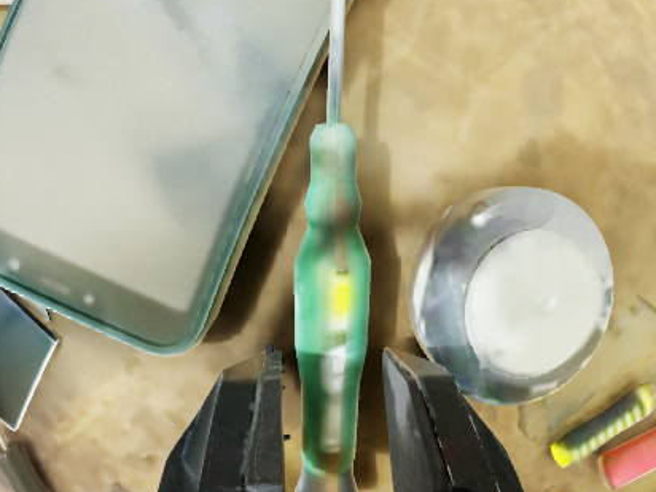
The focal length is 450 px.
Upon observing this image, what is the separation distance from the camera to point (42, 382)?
0.111 metres

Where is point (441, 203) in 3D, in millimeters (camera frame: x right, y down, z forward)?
(28, -11, 112)

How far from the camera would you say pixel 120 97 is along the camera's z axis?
3.54 inches

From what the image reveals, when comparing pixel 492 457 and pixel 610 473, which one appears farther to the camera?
pixel 610 473

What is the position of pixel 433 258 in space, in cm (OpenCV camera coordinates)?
(2.3, 0.2, 9.8)

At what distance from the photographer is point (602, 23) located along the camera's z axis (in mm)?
108

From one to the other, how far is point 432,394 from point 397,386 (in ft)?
0.047

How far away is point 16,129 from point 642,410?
190 mm

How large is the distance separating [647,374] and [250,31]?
154 mm

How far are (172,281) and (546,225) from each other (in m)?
0.085

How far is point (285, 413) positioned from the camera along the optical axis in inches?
4.56

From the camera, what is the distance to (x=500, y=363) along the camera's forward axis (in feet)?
0.323

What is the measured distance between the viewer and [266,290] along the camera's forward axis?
0.112 meters

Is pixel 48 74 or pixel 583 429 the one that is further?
pixel 583 429

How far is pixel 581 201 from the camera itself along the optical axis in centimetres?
11.4

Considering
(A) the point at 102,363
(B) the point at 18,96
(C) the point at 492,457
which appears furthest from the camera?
(A) the point at 102,363

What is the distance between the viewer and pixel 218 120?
0.302ft
